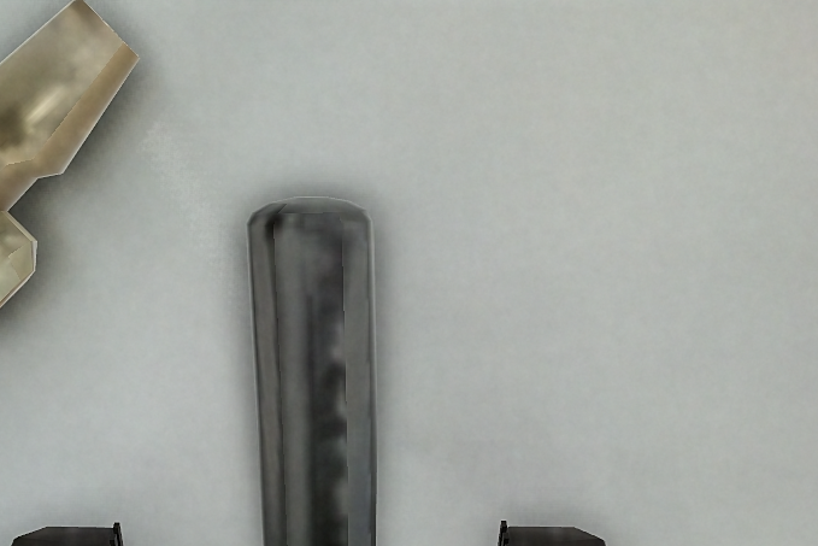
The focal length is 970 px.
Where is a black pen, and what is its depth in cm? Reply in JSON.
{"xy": [321, 248], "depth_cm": 9.6}
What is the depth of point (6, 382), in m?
0.104
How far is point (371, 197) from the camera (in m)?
0.103
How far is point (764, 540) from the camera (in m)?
0.107
